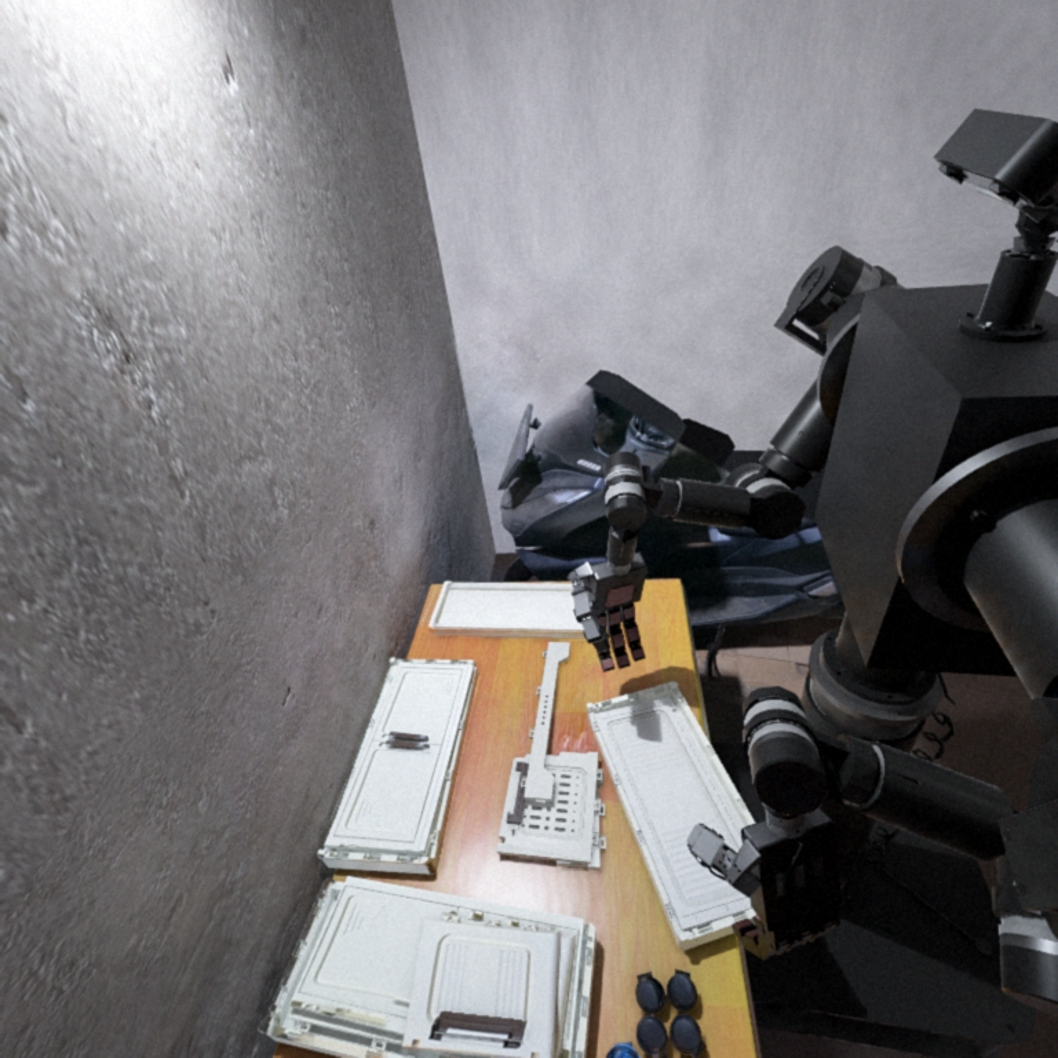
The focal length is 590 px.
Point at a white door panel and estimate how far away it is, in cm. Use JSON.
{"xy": [394, 768], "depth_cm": 123.7}
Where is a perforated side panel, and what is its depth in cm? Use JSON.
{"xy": [588, 772], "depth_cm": 121.0}
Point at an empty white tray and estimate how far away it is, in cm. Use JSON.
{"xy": [550, 605], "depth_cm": 163.7}
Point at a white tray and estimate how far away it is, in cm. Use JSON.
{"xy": [613, 704], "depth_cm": 131.9}
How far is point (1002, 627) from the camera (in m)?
0.451
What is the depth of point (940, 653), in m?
0.648
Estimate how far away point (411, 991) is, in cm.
92.5
